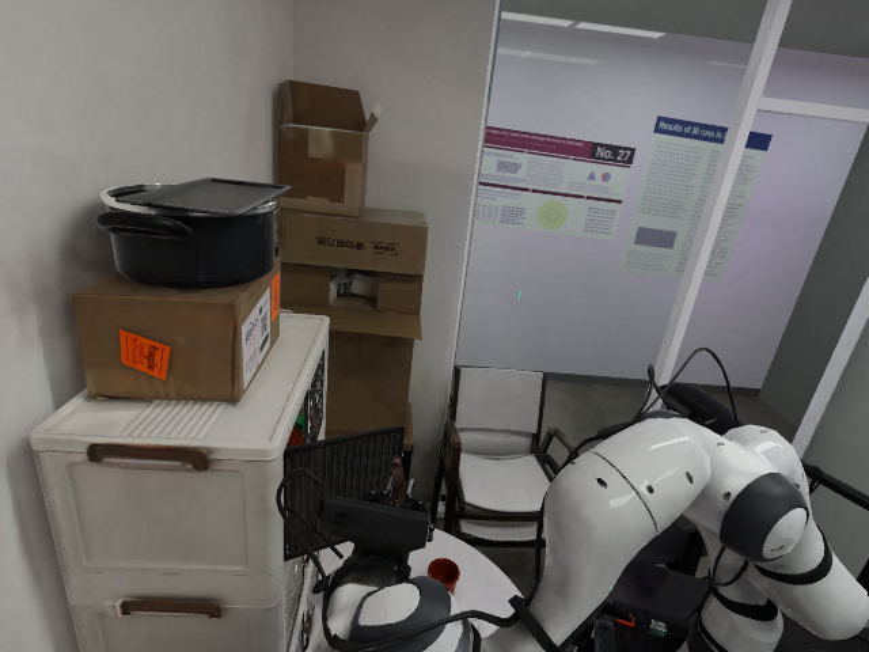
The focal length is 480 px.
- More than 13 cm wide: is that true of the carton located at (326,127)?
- Yes
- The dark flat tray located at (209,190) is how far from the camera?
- 75 cm
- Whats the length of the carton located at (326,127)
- 47 cm
